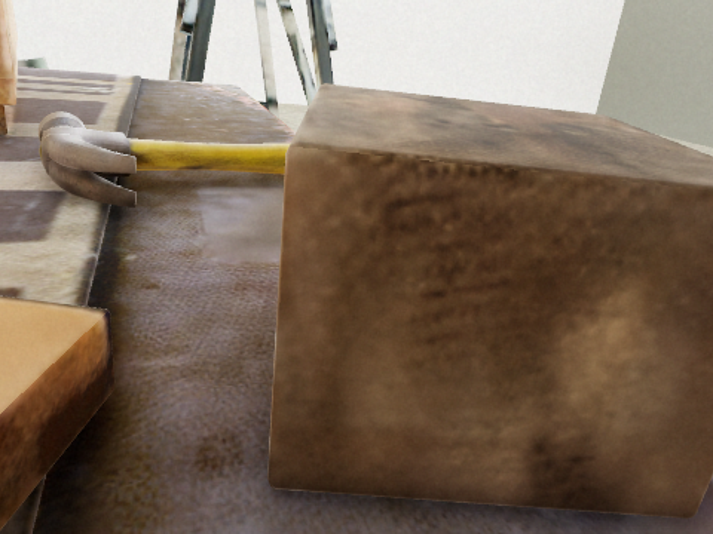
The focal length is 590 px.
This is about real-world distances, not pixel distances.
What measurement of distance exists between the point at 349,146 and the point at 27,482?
7.4 centimetres

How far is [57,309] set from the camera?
114mm

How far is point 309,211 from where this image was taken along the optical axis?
87 millimetres

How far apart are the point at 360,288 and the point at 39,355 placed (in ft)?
0.182

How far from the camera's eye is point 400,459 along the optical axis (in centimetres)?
10.5

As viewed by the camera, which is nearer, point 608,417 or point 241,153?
point 608,417

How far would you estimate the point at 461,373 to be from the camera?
0.098 metres

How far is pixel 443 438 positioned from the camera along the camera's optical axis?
0.103 metres

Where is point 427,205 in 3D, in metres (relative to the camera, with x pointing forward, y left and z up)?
(0.086, -0.010, 0.009)

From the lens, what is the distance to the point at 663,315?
3.68 inches

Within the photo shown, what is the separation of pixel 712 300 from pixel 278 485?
0.262ft

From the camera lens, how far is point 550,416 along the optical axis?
3.98 inches

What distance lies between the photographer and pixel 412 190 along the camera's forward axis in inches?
3.36

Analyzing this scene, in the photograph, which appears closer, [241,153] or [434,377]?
[434,377]

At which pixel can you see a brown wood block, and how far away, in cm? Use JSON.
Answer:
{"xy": [538, 258], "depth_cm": 9.0}

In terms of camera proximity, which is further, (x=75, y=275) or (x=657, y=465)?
(x=75, y=275)

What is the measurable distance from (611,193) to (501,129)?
0.117ft

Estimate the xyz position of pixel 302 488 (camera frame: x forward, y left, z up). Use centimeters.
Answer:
(10.7, 1.0, -4.1)
